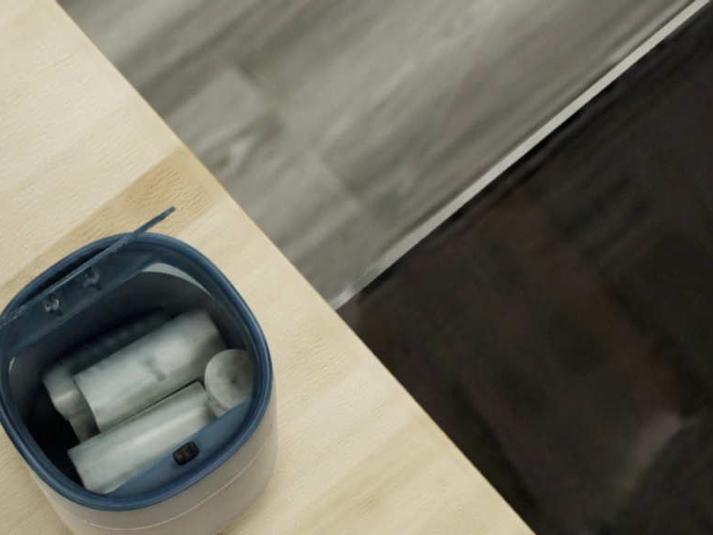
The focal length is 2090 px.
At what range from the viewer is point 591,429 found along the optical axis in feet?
6.72

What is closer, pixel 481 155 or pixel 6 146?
pixel 6 146

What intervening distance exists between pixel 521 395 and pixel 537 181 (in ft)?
0.74

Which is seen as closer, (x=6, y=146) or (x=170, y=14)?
(x=6, y=146)

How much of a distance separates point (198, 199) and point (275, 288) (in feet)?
0.23

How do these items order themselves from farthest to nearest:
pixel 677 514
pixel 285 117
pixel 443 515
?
pixel 285 117 → pixel 677 514 → pixel 443 515

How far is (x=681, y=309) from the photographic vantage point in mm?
2088

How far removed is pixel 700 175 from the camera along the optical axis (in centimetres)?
213.4

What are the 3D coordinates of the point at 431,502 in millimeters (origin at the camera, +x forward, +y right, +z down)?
(1148, 41, 129)

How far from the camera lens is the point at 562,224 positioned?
2117mm

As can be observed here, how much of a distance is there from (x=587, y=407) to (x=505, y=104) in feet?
1.09

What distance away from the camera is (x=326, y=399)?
1.17 metres

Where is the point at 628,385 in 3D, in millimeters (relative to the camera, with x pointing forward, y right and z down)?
(2062, 269, 117)

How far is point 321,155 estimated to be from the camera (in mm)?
2140

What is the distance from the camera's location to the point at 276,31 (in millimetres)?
2185

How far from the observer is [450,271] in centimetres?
210.0

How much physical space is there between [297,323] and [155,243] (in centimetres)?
15.4

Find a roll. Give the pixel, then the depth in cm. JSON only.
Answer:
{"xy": [192, 347], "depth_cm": 111.5}
